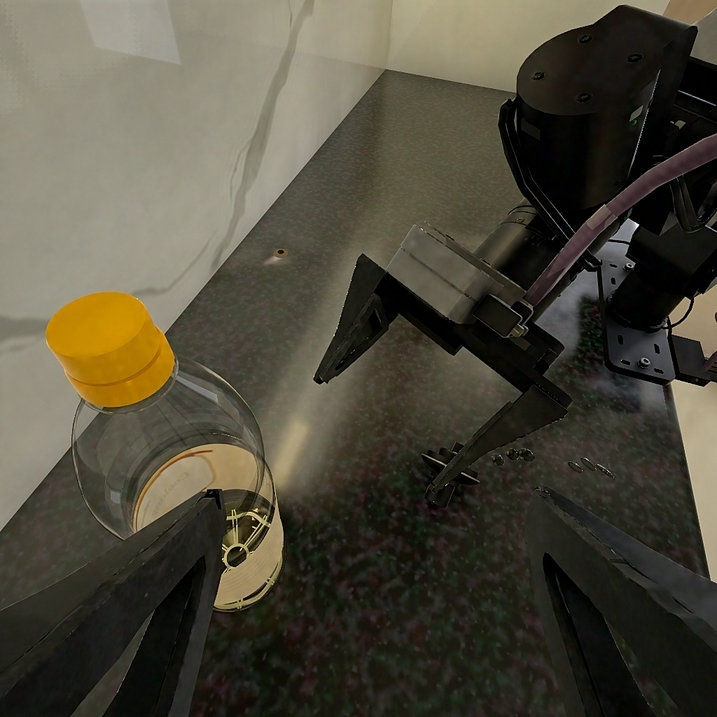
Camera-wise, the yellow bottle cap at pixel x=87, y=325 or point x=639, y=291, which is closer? yellow bottle cap at pixel x=87, y=325
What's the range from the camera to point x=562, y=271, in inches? 6.6
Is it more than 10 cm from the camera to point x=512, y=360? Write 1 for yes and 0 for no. 1
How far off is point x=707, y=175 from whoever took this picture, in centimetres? 23.2
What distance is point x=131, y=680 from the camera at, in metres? 0.075
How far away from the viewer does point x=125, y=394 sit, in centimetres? 13.3
